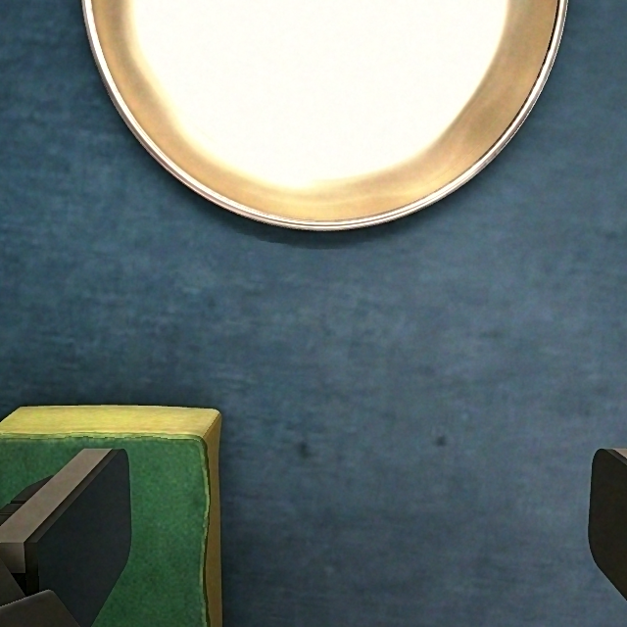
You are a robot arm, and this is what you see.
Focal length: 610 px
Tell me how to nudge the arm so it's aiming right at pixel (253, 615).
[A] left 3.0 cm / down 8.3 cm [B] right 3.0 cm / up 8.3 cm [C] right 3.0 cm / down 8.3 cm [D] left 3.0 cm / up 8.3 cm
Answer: [A]
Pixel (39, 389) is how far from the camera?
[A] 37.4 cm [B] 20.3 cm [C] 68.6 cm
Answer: [B]
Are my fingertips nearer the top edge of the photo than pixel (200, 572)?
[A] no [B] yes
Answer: [B]
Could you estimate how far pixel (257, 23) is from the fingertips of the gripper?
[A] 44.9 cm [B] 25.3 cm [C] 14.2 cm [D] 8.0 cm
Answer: [C]
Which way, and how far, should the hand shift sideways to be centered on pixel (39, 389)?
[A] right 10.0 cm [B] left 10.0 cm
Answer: [B]
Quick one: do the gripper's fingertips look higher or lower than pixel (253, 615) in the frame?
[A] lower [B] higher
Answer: [B]
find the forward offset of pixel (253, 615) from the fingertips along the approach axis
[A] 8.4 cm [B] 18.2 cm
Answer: [A]
